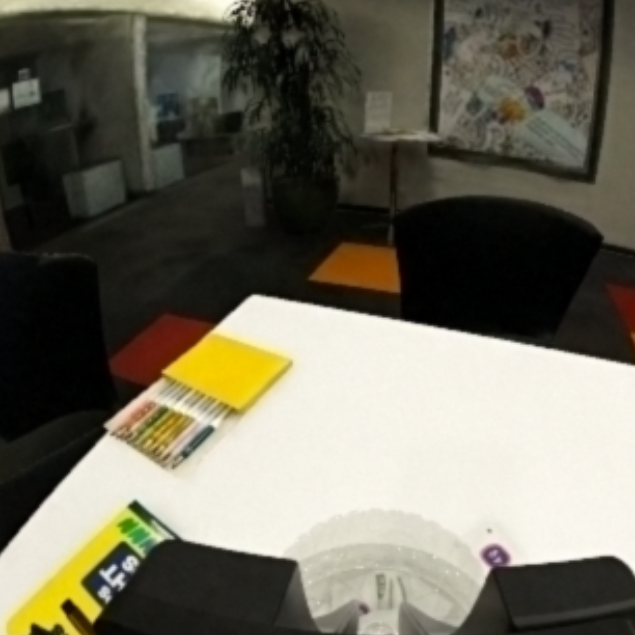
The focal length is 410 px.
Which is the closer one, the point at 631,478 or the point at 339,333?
the point at 631,478

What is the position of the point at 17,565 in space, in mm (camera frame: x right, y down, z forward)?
(-265, 201, 239)

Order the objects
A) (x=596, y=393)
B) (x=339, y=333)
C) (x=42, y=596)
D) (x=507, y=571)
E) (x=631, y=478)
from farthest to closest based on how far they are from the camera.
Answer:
(x=339, y=333), (x=596, y=393), (x=631, y=478), (x=42, y=596), (x=507, y=571)

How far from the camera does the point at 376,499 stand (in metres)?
0.30

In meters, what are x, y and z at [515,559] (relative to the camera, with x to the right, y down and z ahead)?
(0.138, 0.176, 0.234)

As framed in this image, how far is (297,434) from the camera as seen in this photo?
0.37m

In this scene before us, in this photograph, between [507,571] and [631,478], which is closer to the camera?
[507,571]

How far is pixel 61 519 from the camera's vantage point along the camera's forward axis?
0.931ft

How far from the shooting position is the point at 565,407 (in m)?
0.36

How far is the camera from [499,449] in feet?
1.08

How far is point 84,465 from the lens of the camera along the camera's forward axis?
0.34 metres

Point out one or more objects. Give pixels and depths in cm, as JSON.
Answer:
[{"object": "yellow pencil pack", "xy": [231, 382], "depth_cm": 42.0}]

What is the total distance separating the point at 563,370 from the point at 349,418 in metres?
0.26

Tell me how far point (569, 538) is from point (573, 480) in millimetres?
62

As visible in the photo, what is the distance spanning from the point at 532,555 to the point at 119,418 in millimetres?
406

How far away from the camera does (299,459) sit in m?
0.34

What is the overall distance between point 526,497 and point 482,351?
8.19 inches

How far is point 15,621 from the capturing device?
182 millimetres
